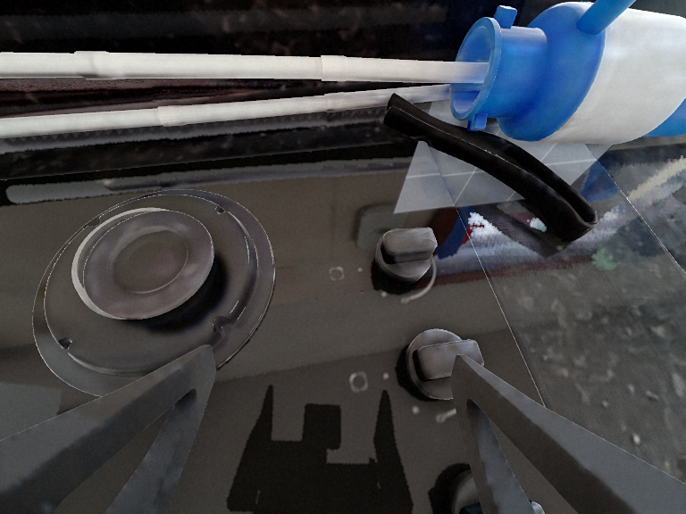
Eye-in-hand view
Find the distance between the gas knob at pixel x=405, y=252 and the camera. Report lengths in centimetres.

approx. 18.3 centimetres

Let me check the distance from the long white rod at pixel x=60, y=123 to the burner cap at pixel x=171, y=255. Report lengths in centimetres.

approx. 19.4 centimetres

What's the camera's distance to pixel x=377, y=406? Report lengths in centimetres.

approx. 17.0 centimetres

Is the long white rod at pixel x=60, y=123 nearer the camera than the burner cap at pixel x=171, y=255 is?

nope

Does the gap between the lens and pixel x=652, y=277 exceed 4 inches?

yep

